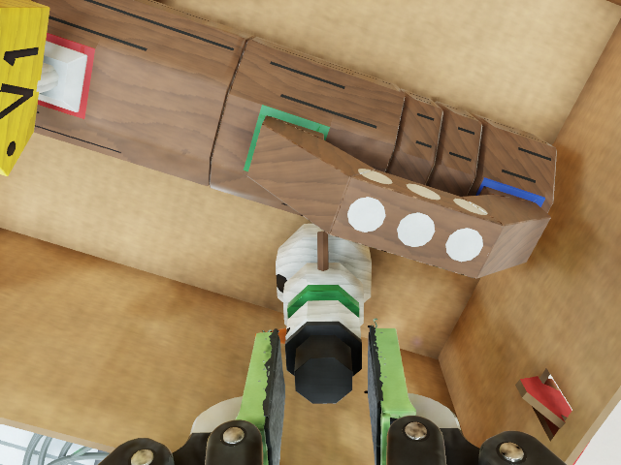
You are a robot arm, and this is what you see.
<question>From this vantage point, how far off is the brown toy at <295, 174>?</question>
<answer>135 mm.</answer>
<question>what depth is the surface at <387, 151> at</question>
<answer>157 mm.</answer>
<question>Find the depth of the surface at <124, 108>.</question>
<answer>154 mm.</answer>
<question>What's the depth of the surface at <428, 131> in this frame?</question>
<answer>162 mm.</answer>
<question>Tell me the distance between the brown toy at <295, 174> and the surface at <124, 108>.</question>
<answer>58 mm.</answer>
